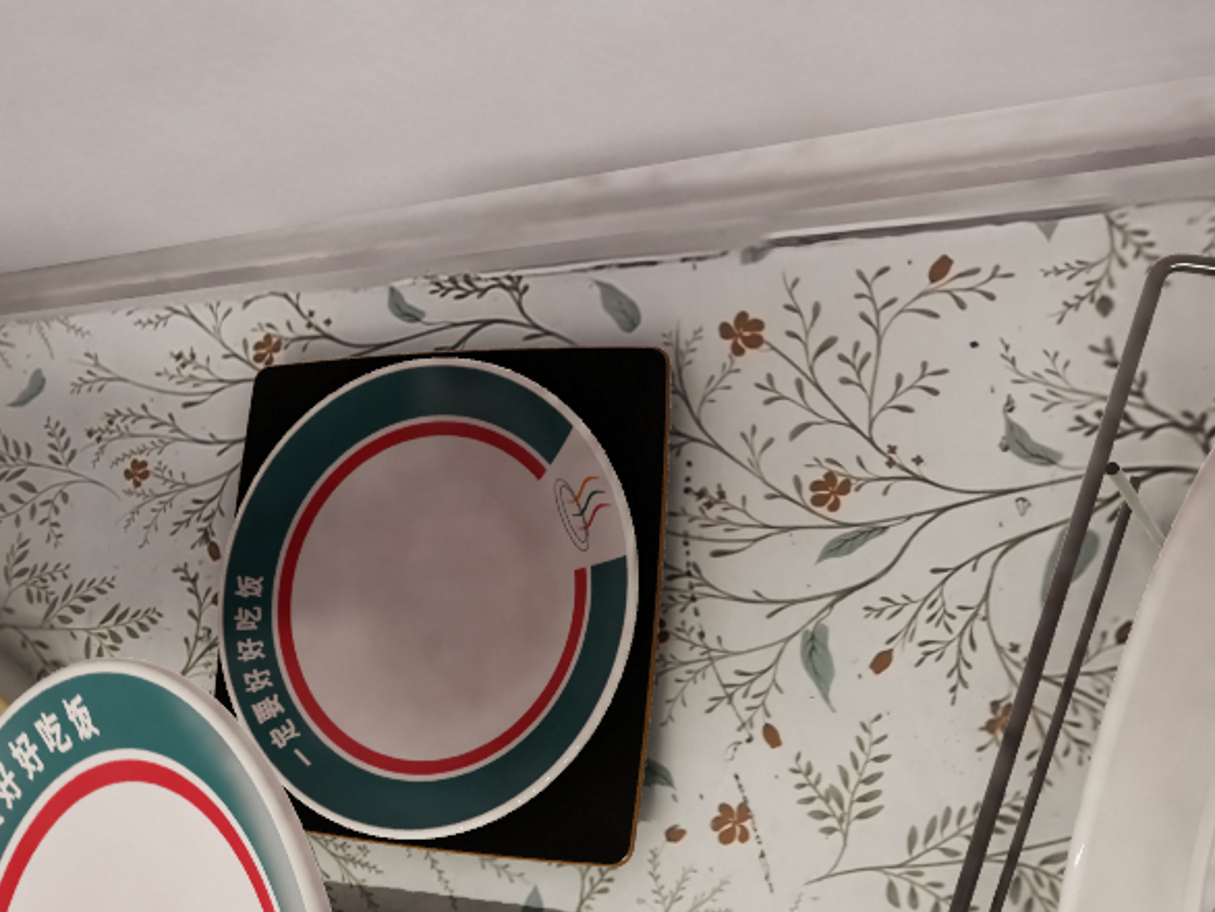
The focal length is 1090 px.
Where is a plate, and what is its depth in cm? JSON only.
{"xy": [457, 577], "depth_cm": 45.5}
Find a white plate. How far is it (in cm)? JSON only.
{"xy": [1195, 790], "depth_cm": 23.3}
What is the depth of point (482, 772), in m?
0.431
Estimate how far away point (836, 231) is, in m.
0.432
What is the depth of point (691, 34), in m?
0.395
